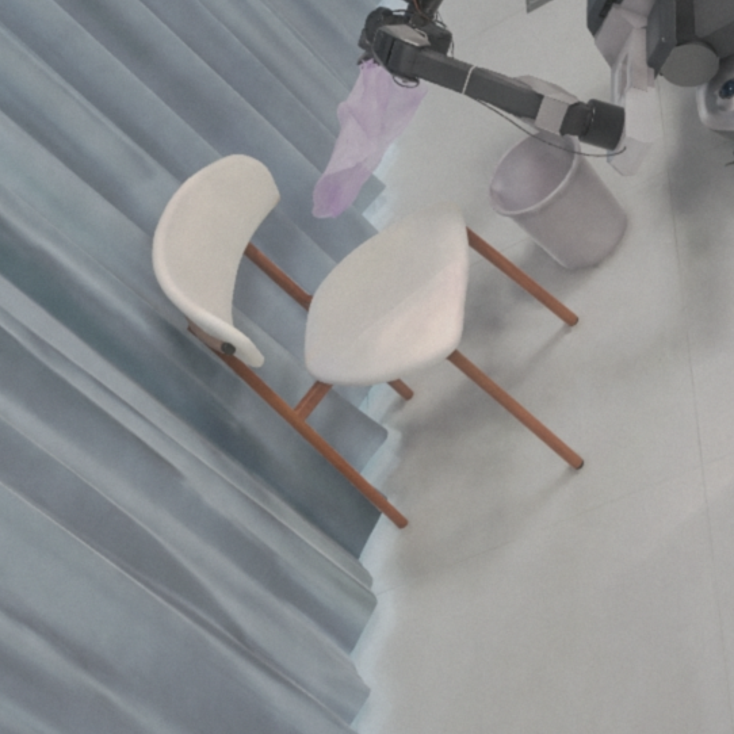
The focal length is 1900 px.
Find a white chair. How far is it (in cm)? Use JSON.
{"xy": [373, 321], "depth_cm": 367.2}
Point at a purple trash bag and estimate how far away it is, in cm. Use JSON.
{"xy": [369, 106], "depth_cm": 385.7}
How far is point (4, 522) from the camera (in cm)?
303.6
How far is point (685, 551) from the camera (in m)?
3.46
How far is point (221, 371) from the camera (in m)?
3.69
